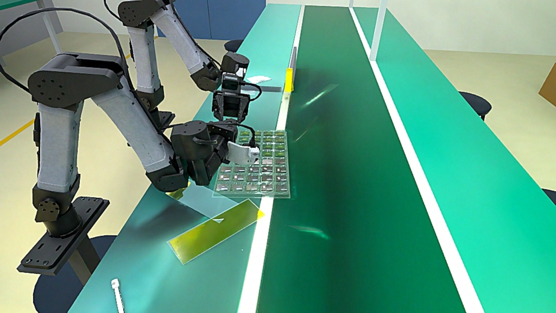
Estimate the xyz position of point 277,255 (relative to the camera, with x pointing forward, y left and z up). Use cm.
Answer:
(69.3, 0.2, -21.8)

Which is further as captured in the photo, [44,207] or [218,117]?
[218,117]

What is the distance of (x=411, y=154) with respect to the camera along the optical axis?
1009 mm

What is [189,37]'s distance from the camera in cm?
87.3

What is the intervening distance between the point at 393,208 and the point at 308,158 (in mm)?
296

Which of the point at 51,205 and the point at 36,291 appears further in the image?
the point at 36,291

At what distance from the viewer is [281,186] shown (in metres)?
0.855

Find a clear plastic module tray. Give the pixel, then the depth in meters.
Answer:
(257, 195), 0.832 meters

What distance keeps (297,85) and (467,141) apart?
2.359 feet

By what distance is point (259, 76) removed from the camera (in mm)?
1490

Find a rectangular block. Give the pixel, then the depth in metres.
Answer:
(289, 88), 1.358 metres

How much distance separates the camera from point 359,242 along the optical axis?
72.5 cm

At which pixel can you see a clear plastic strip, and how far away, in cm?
(213,206), 80.3 cm

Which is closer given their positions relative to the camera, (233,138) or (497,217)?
(233,138)

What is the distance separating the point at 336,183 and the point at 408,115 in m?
0.530

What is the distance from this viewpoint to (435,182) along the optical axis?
0.896 m

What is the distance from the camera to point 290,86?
1.351m

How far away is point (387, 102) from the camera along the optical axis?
1.301m

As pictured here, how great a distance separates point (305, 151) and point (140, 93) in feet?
1.803

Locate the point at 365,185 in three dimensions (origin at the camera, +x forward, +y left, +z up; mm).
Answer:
(888, -249, -81)
